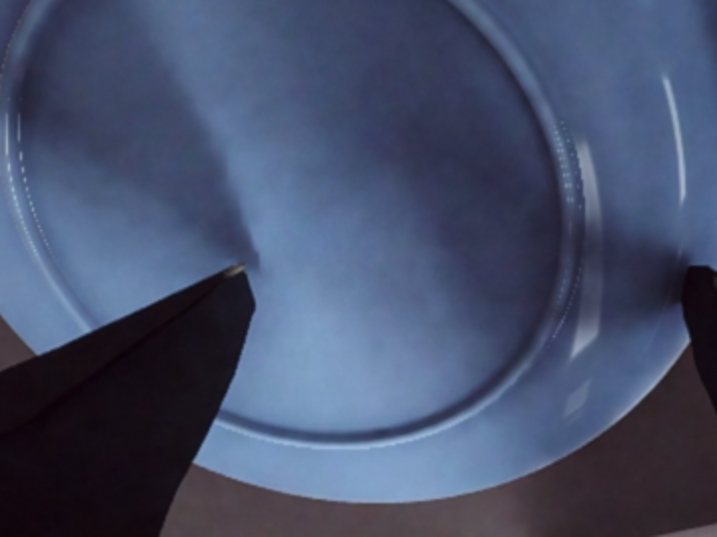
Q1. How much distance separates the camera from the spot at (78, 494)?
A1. 83 millimetres

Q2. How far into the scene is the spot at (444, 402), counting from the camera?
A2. 137 millimetres

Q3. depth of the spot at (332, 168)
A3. 116 millimetres

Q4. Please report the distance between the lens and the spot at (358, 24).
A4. 101 millimetres

